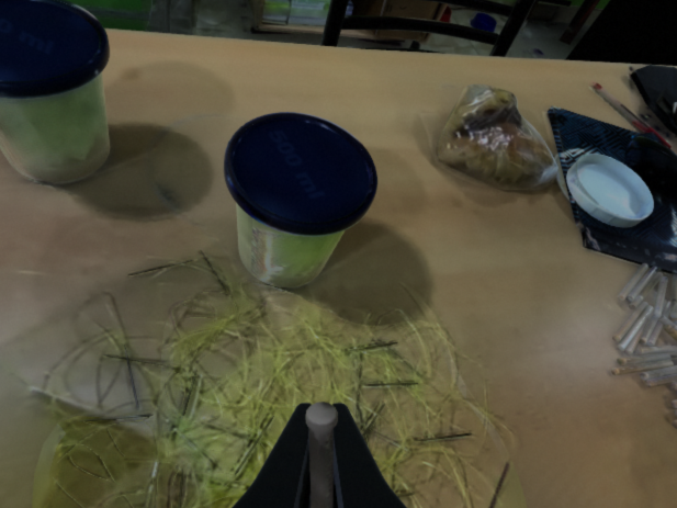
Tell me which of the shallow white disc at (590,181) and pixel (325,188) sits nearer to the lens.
pixel (325,188)
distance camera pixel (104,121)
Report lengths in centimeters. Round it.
34
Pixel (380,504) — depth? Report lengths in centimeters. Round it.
6
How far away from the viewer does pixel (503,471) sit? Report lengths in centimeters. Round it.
31
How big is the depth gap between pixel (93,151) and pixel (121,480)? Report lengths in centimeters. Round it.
9
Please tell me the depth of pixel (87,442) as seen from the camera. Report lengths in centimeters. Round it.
25
